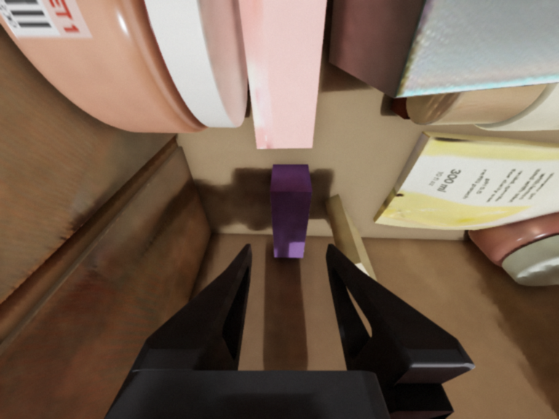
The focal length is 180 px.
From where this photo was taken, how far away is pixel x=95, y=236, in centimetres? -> 10.3
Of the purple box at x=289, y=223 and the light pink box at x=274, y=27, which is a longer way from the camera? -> purple box
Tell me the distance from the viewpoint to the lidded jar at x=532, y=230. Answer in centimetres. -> 18.8
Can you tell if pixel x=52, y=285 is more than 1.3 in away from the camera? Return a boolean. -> true
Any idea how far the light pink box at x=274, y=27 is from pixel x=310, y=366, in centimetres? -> 26.0
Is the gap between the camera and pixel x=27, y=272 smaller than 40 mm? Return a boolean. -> false
